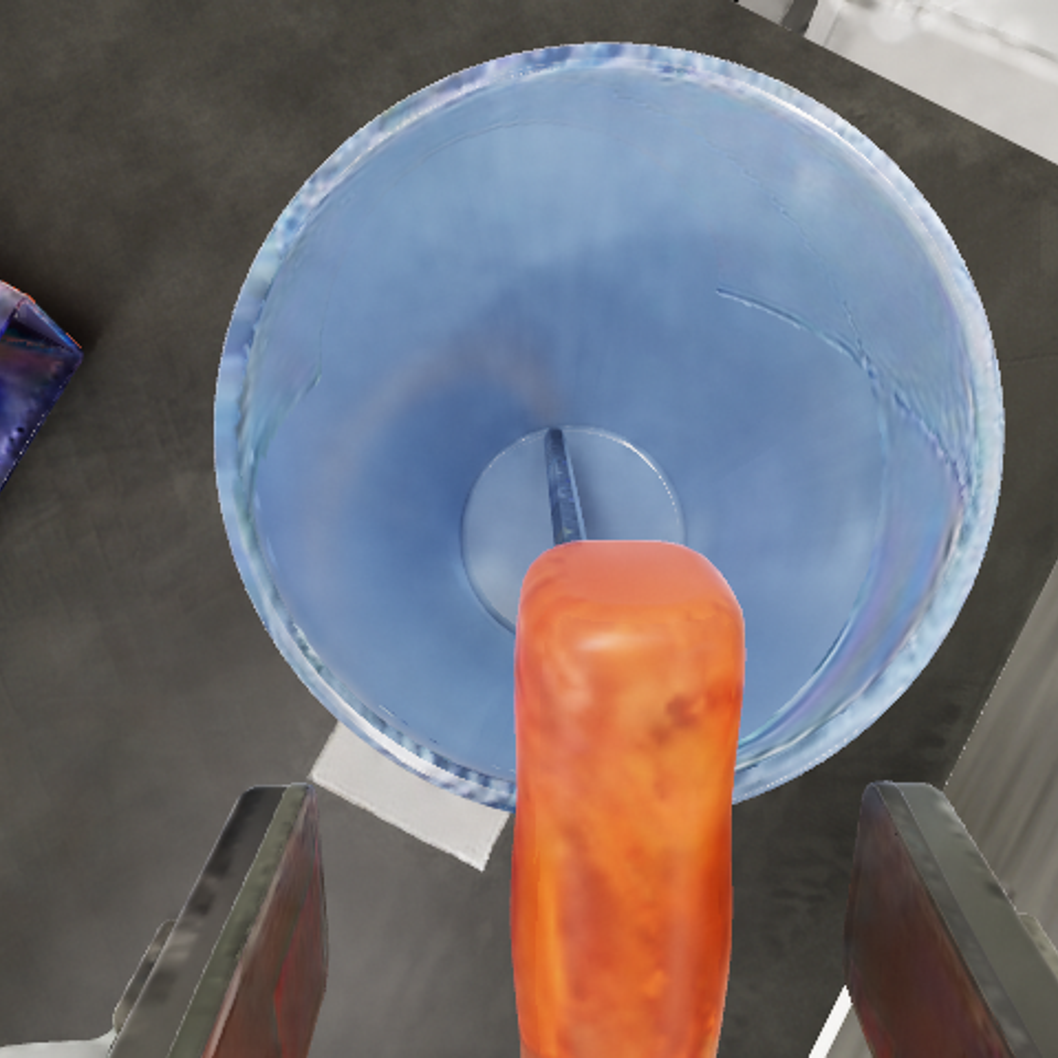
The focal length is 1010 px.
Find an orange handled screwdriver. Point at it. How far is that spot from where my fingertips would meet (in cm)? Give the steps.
Where the fingertips would meet: pixel (583, 858), depth: about 9.6 cm
Orange handled screwdriver: pixel (635, 922), depth: about 8.0 cm
Ahead = object depth - fingertip depth = 8.0 - 9.6 = -1.6 cm
Right of the fingertips: about 0.3 cm
Down from the fingertips: about 0.0 cm
Distance = sqrt(ahead^2 + right^2 + down^2) = sqrt((-1.6)^2 + 0.3^2 + 0.0^2) = 1.6 cm
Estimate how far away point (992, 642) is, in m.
0.24
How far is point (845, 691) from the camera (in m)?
0.12
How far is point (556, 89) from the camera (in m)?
0.12
